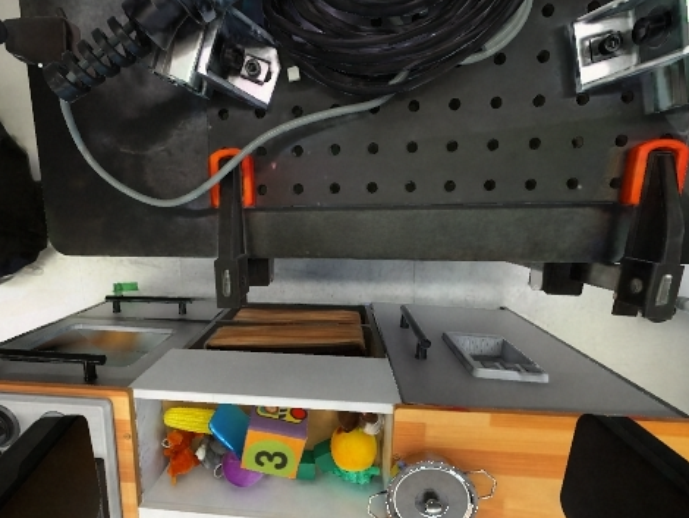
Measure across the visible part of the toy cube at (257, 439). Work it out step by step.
Actual span ≈ 11.9 cm
Endpoints: (215, 437), (304, 443)
Span in pixels = √((304 − 215)² + (443 − 437)²) = 89 px
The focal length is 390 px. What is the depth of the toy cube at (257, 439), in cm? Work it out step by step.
Distance from the camera = focal length × actual span ÷ span in pixels = 390 × 11.9 ÷ 89 = 52.1 cm
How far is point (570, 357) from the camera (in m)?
0.637
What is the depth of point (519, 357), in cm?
61.8
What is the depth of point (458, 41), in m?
0.218
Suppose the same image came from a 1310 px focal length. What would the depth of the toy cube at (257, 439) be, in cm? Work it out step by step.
Distance from the camera = focal length × actual span ÷ span in pixels = 1310 × 11.9 ÷ 89 = 175.2 cm
